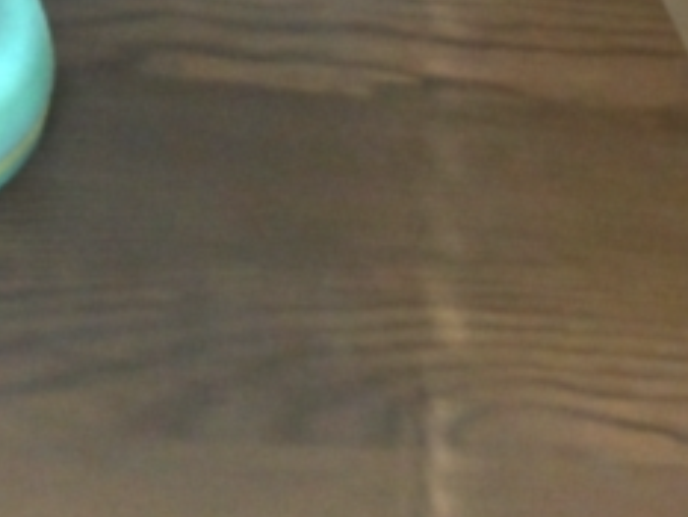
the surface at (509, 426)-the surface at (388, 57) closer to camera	the surface at (509, 426)
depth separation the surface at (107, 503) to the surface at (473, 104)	19.5 cm
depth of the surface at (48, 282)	48.9 cm
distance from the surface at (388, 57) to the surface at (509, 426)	19.8 cm
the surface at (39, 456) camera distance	43.9 cm
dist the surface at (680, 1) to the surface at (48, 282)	37.0 cm
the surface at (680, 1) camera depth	71.9 cm
